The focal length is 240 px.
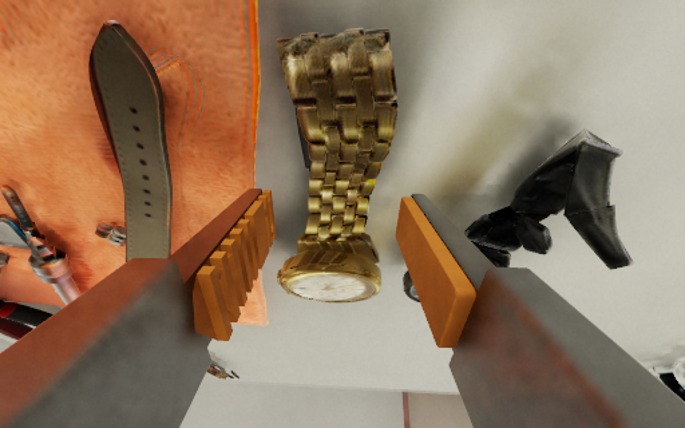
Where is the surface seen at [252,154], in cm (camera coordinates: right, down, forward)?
(-3.1, -2.1, 8.1)

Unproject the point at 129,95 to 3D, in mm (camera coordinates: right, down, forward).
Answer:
(-56, -31, 62)

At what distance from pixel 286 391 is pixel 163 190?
6.455ft

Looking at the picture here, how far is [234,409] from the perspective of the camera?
4.840 feet

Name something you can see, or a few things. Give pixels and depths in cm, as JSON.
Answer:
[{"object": "bracelet links", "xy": [121, 238], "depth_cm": 10.9}, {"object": "leather strap watch", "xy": [117, 92], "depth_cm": 6.2}, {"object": "black watch", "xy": [573, 191], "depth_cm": 7.3}, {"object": "big gold watch", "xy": [361, 62], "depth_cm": 4.7}, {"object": "small screwdriver", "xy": [16, 202], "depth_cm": 9.2}]

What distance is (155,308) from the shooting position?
0.03 meters

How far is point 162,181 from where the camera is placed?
0.274ft

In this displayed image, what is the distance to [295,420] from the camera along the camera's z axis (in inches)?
59.52

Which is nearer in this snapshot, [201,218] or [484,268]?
[484,268]

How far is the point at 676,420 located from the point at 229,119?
93mm

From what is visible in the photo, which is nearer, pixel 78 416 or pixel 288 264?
pixel 78 416

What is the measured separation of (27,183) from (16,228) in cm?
3.4

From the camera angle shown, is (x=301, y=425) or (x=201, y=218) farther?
(x=301, y=425)

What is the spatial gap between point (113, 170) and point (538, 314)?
12.2 cm

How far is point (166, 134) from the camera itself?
0.245 ft

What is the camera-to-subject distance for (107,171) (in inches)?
3.37

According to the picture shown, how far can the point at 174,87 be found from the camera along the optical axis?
64 millimetres

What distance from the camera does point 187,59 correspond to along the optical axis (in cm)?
6.0
